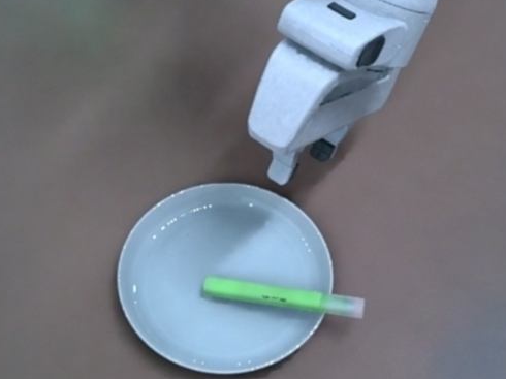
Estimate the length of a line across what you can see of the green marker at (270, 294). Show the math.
True size ≈ 10.1 cm
Endpoints: (203, 285), (320, 302)
Size in pixels = √((320 − 203)² + (302 − 285)²) = 118 px
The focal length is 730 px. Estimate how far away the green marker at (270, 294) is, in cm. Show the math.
Depth = focal length × true size ÷ size in pixels = 730 × 10.1 ÷ 118 = 62.5 cm
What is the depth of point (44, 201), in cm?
67.9
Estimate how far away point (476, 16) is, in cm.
87.9
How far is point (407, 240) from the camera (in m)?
0.687
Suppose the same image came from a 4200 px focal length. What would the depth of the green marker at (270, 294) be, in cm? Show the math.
Depth = focal length × true size ÷ size in pixels = 4200 × 10.1 ÷ 118 = 359.5 cm
